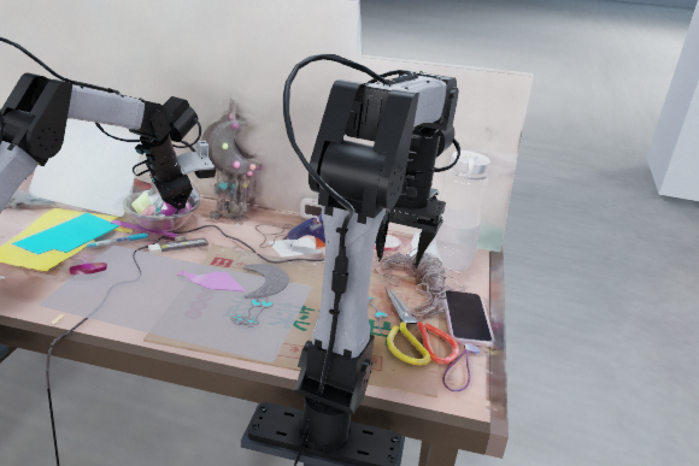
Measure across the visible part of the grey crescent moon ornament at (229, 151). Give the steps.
Physical size: about 24.8 cm
Edges: (225, 113), (239, 223)
Size in the image = sqrt((239 - 225)^2 + (223 - 113)^2) = 111 px
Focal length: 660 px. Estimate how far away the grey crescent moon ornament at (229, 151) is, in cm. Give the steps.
Depth = focal length * physical size / size in the image = 660 * 24.8 / 111 = 147.5 cm
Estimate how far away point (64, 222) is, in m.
1.444
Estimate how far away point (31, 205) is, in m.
1.507
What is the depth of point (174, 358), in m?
1.040
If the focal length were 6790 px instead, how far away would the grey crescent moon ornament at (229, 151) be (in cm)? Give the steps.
Depth = focal length * physical size / size in the image = 6790 * 24.8 / 111 = 1517.0 cm
